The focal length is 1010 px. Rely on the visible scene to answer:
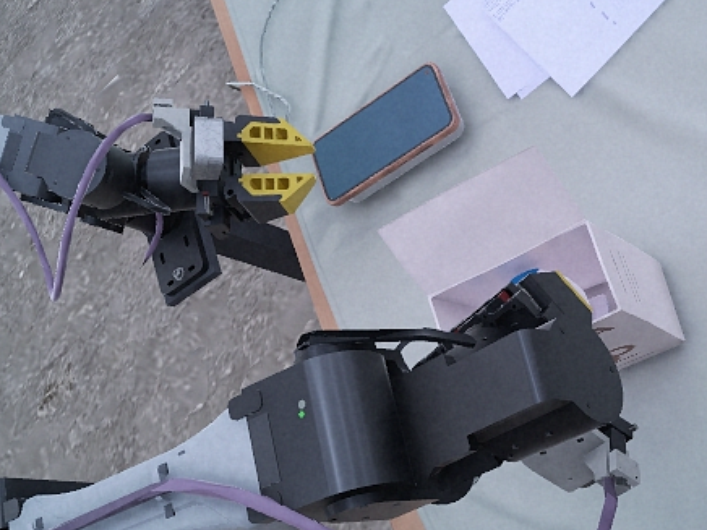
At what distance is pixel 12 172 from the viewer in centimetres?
90.4

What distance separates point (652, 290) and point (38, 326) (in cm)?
181.8

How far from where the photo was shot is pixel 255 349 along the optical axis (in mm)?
1855

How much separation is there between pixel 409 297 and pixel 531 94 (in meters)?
0.225

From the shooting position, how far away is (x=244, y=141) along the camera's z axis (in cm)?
87.3

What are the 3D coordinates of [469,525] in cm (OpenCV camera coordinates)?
(10.4, 23.3, 89.5)

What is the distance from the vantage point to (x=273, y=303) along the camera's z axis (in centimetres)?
186.1

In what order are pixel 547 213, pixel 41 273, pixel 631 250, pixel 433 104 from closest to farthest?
pixel 547 213
pixel 631 250
pixel 433 104
pixel 41 273

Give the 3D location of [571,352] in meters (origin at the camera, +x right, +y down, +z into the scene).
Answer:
(0.105, 0.042, 0.481)

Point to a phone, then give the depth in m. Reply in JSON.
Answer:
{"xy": [414, 119], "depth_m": 0.972}

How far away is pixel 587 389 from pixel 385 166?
535mm

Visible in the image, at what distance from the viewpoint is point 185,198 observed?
2.903 ft

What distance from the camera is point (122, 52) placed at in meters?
2.438

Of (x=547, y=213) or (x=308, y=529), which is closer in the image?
(x=308, y=529)

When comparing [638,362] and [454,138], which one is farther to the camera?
[454,138]

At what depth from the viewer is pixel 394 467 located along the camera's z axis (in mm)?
466

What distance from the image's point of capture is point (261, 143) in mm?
876

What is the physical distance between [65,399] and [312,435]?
1.818 m
